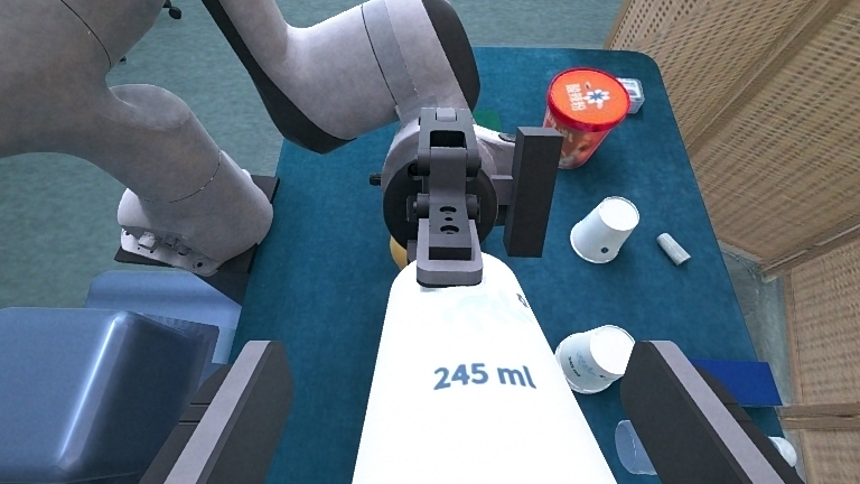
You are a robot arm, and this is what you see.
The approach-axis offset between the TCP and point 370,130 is 277 mm.
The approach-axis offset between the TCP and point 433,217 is 50 mm.
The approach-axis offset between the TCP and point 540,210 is 171 mm.
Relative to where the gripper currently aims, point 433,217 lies 6 mm to the left and 15 mm up.
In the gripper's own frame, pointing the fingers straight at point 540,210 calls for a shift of 70 mm to the right and 36 mm down.
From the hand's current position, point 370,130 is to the left.
